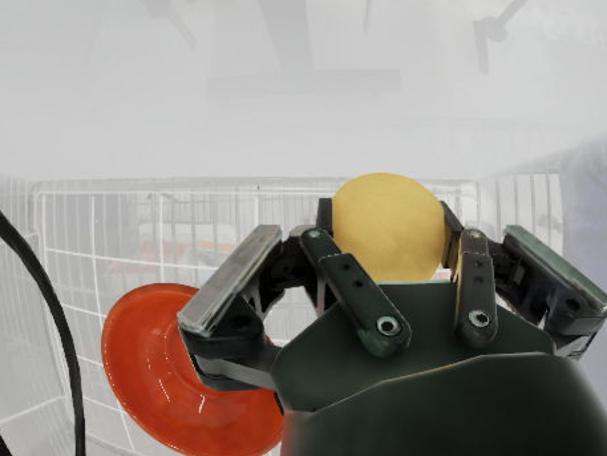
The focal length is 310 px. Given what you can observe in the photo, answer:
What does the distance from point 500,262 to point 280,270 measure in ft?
0.30

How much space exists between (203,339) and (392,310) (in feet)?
0.16

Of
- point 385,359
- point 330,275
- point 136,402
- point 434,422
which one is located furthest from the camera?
point 136,402

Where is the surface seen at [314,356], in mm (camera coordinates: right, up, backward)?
(2, -33, -75)

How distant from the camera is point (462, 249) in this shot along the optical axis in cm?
11.1

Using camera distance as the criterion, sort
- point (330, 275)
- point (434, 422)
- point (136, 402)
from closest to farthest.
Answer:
point (434, 422) < point (330, 275) < point (136, 402)

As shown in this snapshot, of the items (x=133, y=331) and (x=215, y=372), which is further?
(x=133, y=331)

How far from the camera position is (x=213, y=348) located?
0.08 meters

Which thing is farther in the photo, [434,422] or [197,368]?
[197,368]

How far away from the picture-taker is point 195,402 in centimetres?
25.0

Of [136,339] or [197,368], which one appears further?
[136,339]

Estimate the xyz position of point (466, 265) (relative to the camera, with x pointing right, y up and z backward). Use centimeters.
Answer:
(5.4, -1.4, -9.5)

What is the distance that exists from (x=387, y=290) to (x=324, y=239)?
0.03m

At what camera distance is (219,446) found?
21.8cm

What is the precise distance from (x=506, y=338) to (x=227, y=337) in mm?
77

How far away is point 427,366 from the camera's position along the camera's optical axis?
0.228ft

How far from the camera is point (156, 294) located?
0.21 metres

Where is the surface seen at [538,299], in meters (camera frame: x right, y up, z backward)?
(0.093, -0.032, -0.099)

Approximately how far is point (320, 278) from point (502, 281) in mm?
81

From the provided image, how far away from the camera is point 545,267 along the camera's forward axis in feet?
0.30

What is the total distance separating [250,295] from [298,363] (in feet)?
0.11

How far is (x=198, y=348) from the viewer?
78 mm

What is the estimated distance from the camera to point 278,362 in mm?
76
